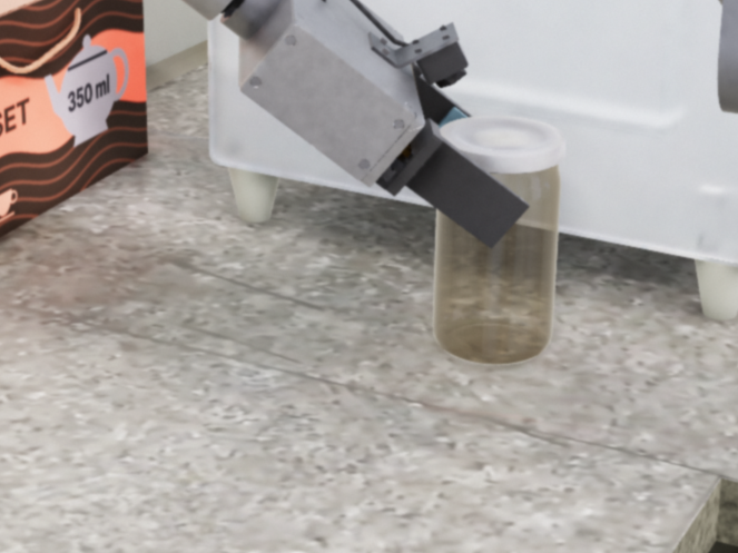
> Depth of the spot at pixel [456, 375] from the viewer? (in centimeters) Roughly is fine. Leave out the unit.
107
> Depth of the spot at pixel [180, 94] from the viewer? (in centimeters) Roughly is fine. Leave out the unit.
151
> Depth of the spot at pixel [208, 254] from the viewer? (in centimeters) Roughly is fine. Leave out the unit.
122
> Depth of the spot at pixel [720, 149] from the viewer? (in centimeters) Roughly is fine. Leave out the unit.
109
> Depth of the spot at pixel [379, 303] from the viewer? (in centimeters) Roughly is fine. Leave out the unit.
116
